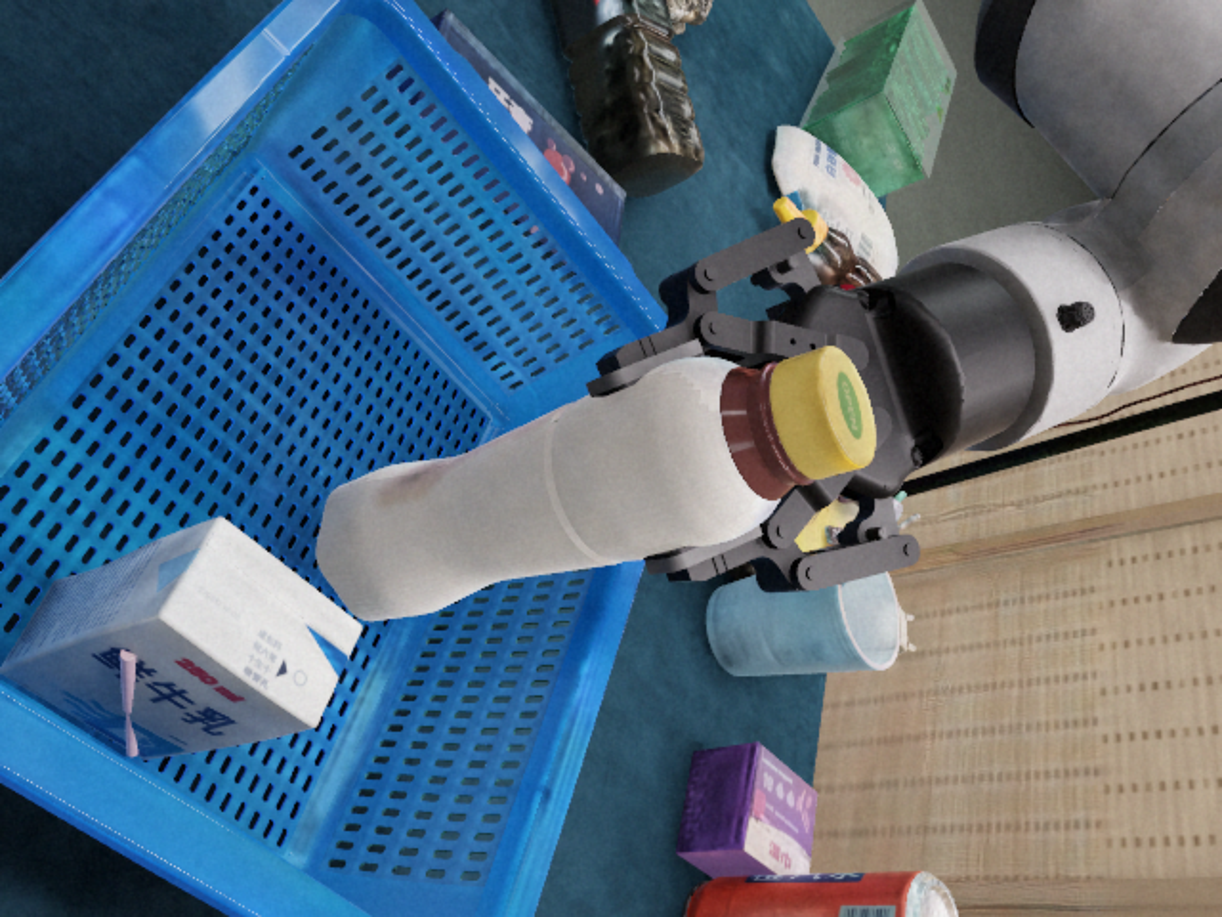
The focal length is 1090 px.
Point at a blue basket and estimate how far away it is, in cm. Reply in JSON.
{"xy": [147, 249], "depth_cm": 43.8}
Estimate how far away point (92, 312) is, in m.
0.415
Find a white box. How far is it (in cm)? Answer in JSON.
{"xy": [201, 661], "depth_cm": 32.7}
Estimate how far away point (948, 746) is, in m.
1.385
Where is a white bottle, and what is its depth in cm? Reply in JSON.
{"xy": [713, 478], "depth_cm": 33.8}
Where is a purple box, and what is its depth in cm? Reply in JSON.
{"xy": [728, 784], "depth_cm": 63.8}
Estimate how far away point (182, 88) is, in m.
0.500
